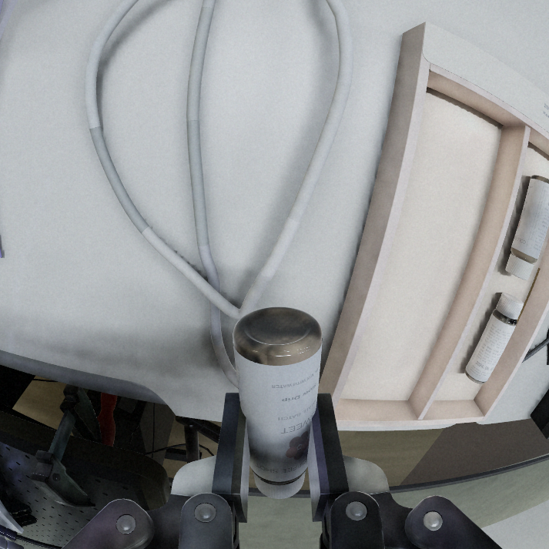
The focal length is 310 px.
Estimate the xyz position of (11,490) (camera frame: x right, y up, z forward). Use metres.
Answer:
(-0.399, -0.310, 0.257)

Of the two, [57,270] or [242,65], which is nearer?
[242,65]

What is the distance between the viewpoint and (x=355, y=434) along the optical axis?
1330 mm

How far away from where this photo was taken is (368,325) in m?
0.21

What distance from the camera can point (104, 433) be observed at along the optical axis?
1.007 feet

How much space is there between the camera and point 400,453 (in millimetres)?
1436

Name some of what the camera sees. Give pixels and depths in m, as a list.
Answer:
- light grey cable (209, 6): 0.127 m
- small bottle (265, 335): 0.078 m

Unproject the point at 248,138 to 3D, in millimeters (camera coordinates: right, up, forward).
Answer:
(-15, 79, 168)

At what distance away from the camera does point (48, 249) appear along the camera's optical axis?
18.6cm

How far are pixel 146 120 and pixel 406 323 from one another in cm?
22.1

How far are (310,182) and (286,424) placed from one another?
11.0 cm

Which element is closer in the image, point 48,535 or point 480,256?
point 480,256

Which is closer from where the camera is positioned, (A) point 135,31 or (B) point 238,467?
(B) point 238,467

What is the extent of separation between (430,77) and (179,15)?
0.486 feet

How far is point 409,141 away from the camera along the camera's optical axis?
0.14m

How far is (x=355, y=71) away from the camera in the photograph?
6.01 inches

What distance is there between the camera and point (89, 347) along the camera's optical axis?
22.0 cm

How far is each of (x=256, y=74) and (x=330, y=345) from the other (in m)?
0.19
